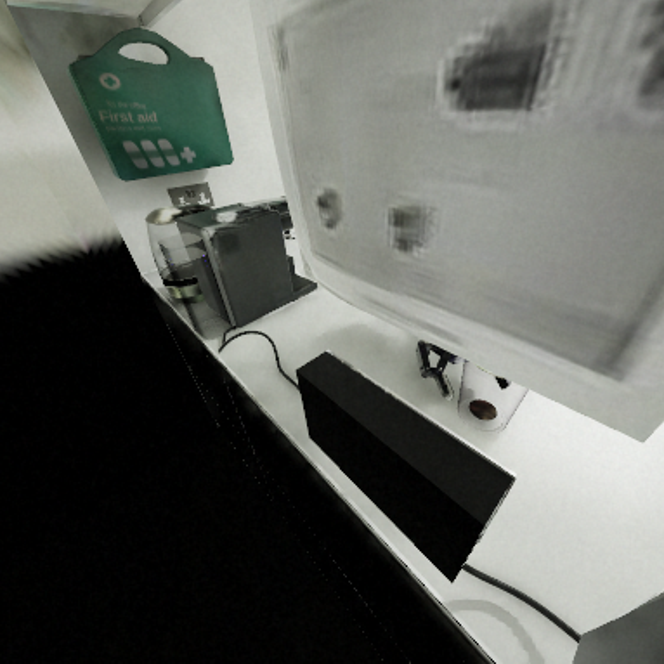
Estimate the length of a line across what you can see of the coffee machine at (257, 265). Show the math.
Actual size ≈ 26.5 cm
Edges: (228, 206), (279, 308)
Size in pixels = √((279 - 228)² + (308 - 206)²) = 114 px
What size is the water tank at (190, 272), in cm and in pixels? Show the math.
Actual size ≈ 23.8 cm
Edges: (177, 234), (214, 339)
Size in pixels = √((214 - 177)² + (339 - 234)²) = 111 px
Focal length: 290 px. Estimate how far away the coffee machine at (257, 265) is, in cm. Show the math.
Distance from the camera = focal length · actual size / size in pixels = 290 · 26.5 / 114 = 67.4 cm
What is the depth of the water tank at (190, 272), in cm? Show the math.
Distance from the camera = focal length · actual size / size in pixels = 290 · 23.8 / 111 = 62.2 cm
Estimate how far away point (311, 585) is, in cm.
101.1
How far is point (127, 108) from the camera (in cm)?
77.7
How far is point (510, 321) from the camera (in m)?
0.112
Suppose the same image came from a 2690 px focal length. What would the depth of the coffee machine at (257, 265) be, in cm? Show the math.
Distance from the camera = focal length · actual size / size in pixels = 2690 · 26.5 / 114 = 625.3 cm
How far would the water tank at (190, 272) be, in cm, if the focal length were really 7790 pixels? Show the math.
Distance from the camera = focal length · actual size / size in pixels = 7790 · 23.8 / 111 = 1670.3 cm
